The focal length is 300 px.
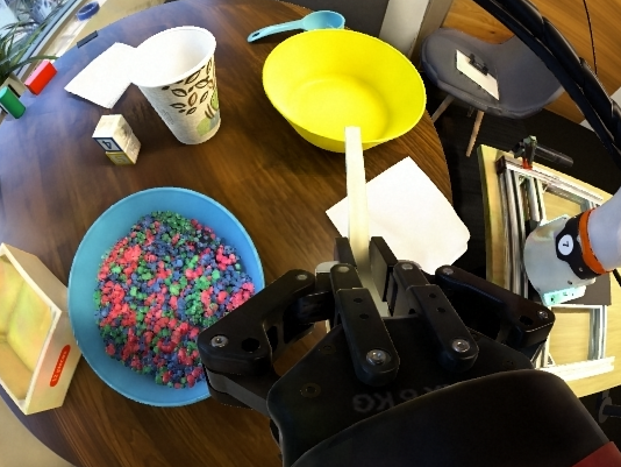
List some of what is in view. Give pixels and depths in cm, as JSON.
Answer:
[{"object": "yellow bowl", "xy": [337, 91], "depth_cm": 34.3}, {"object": "cup", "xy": [165, 71], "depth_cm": 26.1}, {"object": "cream box", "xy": [35, 313], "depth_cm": 23.1}, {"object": "chair", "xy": [529, 84], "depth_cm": 112.0}, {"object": "blue bowl", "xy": [181, 202], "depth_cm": 23.3}]

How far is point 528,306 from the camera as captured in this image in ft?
0.30

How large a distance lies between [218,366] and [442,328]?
0.07m

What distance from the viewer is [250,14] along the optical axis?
1.301 feet

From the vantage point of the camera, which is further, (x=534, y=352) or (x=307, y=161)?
(x=307, y=161)

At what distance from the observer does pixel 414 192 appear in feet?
1.02

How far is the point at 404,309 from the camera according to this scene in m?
0.11

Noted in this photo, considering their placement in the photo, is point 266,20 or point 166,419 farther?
point 266,20

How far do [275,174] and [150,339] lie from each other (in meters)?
0.20

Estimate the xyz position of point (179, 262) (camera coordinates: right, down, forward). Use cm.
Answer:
(-11.2, 2.6, 23.7)

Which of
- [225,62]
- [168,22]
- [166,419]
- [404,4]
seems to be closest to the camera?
[166,419]

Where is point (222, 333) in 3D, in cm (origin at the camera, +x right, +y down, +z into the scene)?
(-2.7, 3.1, 8.5)

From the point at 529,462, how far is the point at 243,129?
0.35 meters

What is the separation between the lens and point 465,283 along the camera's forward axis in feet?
0.37

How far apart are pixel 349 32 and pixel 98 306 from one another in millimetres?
402

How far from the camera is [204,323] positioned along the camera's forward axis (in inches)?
8.57

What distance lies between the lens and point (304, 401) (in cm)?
6.6

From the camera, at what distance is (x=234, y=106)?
0.33 m
